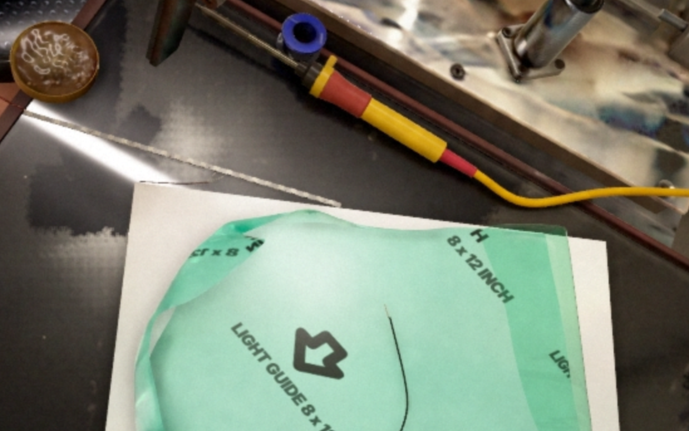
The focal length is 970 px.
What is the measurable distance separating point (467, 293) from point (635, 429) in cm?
13.3

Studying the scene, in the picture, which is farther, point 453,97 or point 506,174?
point 453,97

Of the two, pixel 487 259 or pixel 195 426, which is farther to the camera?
pixel 487 259

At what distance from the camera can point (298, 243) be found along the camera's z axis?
23.32 inches

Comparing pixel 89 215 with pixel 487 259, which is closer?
pixel 89 215

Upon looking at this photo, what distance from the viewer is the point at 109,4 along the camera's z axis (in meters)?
0.622

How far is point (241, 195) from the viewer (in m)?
0.598

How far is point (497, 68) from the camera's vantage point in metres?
0.708

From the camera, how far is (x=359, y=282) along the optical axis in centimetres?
59.3

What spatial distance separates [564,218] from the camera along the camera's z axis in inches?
25.65

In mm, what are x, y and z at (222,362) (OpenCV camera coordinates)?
(-70, 84, 554)

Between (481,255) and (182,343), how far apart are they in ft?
0.650

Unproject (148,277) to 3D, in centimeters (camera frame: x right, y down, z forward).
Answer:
(-11.4, 3.6, 56.1)

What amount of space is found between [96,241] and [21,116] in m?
0.091

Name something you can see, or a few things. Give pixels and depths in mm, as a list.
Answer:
- led strip (53, 121): 582 mm
- round golden-brown container (39, 53): 589 mm
- yellow soldering iron (315, 81): 619 mm

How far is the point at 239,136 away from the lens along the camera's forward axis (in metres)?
0.612

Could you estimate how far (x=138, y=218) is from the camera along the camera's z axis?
0.572 m

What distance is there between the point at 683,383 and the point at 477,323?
0.468 feet
